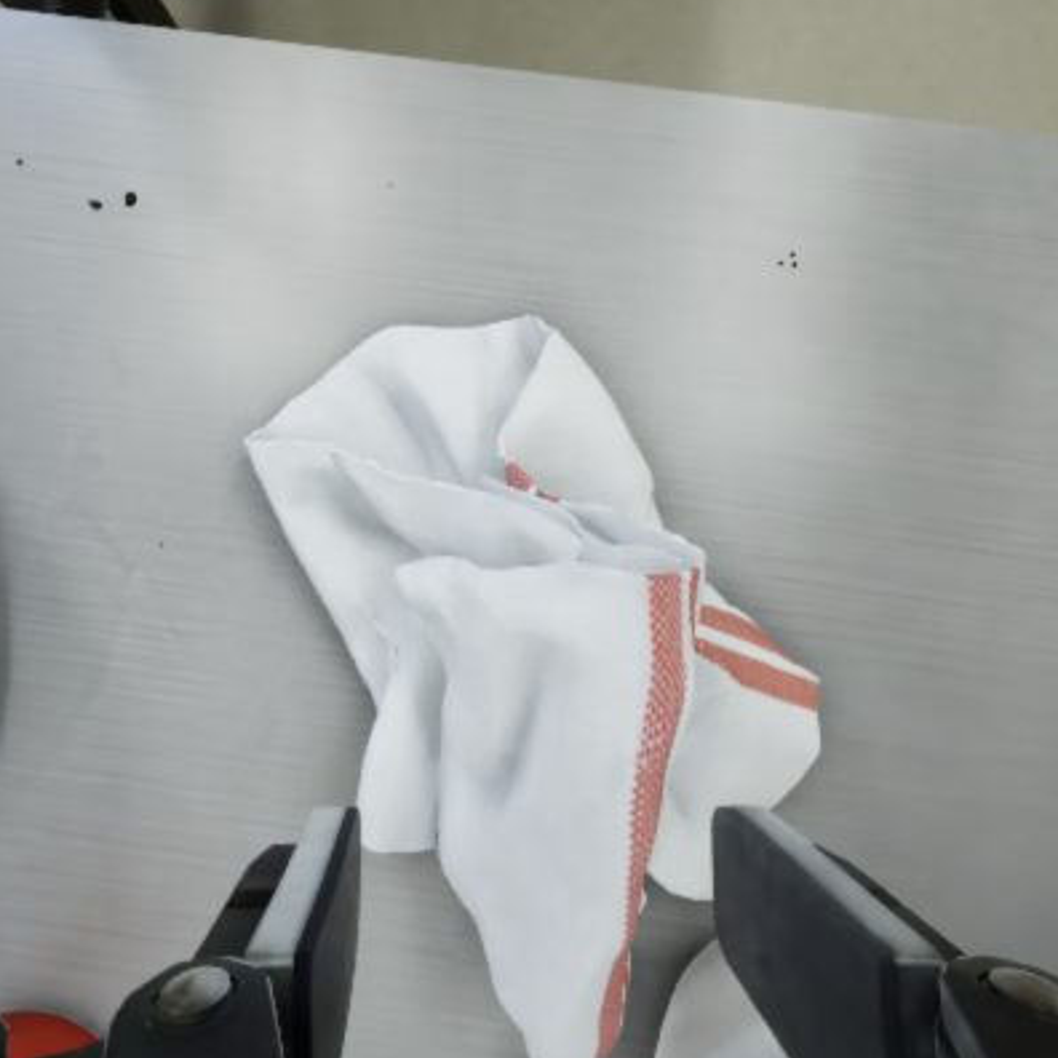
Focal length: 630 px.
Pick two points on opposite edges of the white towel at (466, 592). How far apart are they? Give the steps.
Actual size ≈ 20.5 cm
Edges: (313, 384), (692, 900)
Apparent size = sqrt((692 - 313)^2 + (900 - 384)^2) = 640 px
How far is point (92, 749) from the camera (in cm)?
22.9
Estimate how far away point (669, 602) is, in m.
0.144
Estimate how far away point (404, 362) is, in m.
0.211
